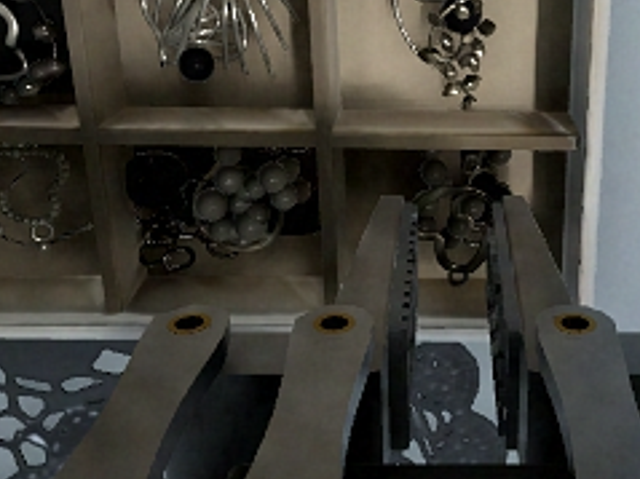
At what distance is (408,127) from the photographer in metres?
0.18

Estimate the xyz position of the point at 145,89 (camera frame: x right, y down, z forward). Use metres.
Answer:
(-0.037, -0.033, 0.202)

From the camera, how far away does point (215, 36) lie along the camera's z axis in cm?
19.5

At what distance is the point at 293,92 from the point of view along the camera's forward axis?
198 mm

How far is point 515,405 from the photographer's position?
13.8 centimetres

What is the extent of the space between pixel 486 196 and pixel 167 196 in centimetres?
7.1

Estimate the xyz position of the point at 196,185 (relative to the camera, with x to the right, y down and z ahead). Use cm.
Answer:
(-2.6, -1.2, 20.3)

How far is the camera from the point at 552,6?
18.2 cm

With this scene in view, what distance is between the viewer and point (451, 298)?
0.20 metres

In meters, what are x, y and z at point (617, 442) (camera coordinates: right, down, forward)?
(0.033, 0.022, 0.098)

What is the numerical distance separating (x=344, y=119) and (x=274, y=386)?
3.15 inches

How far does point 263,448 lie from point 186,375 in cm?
1.9

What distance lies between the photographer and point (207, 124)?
0.19 m

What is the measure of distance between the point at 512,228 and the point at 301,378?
6.6 cm

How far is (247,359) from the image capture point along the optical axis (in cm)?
12.9

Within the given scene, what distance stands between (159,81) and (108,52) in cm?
1.3

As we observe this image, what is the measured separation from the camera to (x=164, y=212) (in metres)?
0.21
